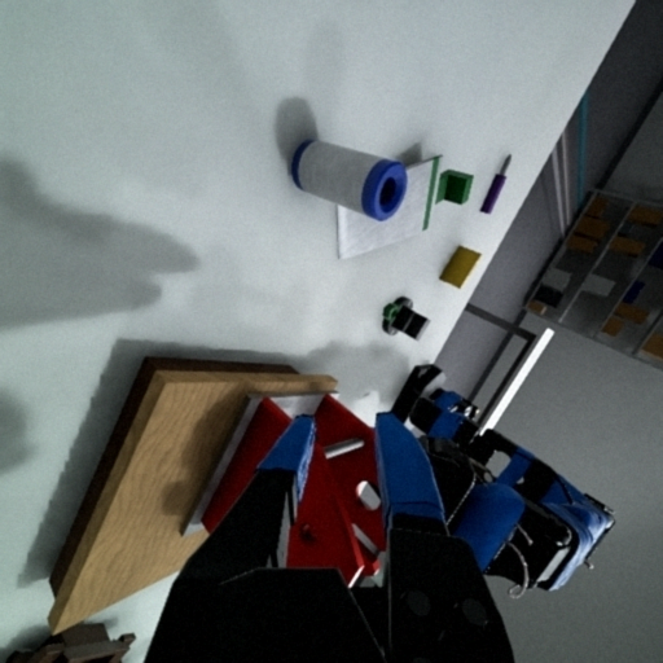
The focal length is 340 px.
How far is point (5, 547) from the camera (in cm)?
16.4
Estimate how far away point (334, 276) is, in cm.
24.9
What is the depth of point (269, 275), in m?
0.203
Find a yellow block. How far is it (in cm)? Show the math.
Location: (464, 257)
Edges: (449, 284), (470, 250)
Apparent size = √((470 - 449)² + (284 - 250)²) = 40 px
True size ≈ 4.4 cm
Depth = focal length × true size / apparent size = 340 × 4.4 / 40 = 37.4 cm
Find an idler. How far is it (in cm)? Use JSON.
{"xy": [355, 183], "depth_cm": 15.2}
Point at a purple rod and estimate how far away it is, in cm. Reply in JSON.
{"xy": [495, 185], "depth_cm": 36.9}
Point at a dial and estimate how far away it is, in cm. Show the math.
Location: (404, 321)
Edges: (383, 313), (429, 322)
Apparent size = √((429 - 383)² + (322 - 313)²) = 47 px
True size ≈ 4.7 cm
Depth = focal length × true size / apparent size = 340 × 4.7 / 47 = 34.0 cm
